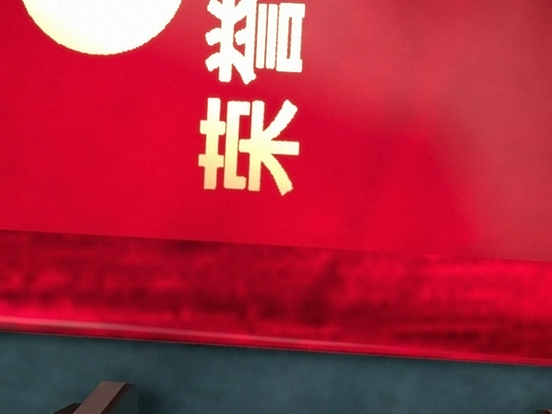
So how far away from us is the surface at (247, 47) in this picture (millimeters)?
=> Approx. 140 mm.
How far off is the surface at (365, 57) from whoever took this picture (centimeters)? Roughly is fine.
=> Approx. 14 cm.
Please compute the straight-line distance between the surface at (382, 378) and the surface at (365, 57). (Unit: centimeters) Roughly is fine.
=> Approx. 7 cm.
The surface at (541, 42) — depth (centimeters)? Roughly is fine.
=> Approx. 14 cm.
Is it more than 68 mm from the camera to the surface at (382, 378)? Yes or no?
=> Yes.
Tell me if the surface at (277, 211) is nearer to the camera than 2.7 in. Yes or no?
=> No.
